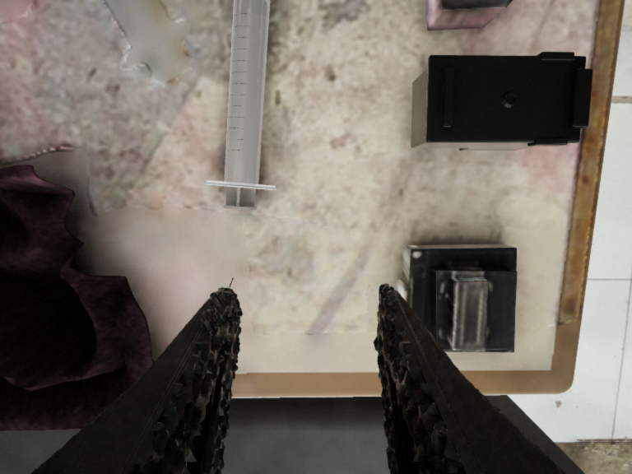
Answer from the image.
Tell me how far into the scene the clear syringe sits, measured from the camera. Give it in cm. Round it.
16 cm.
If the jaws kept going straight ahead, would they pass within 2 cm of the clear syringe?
No.
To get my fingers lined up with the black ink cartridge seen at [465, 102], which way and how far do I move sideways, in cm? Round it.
6 cm right.
